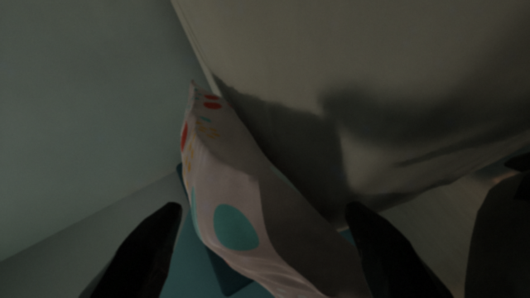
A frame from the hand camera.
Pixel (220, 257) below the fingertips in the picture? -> yes
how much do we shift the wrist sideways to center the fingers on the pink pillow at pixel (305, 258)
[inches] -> right: 1.3 in
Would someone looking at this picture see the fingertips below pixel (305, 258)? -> no
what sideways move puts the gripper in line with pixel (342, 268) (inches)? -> right: 3.0 in
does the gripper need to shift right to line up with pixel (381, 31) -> yes
